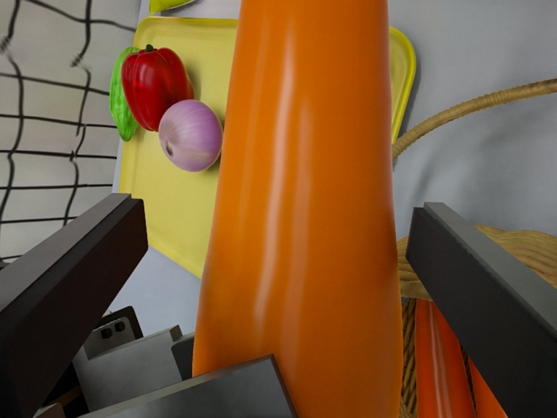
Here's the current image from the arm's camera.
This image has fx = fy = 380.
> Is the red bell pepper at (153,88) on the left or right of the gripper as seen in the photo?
Left.
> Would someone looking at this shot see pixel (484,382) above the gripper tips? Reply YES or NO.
NO.
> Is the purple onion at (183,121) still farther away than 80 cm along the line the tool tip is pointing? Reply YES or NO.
NO
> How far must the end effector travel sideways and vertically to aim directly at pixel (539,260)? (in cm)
11.5 cm right and 4.8 cm down.
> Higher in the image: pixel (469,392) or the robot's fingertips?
In the image, the robot's fingertips appear higher than pixel (469,392).
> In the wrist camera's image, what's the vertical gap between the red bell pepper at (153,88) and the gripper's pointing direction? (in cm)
0.5 cm up.
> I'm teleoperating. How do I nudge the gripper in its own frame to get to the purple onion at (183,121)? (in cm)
Move 10.2 cm left, 2.7 cm down and 34.0 cm forward.
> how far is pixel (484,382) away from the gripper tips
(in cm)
The fingertips are 24.1 cm from pixel (484,382).
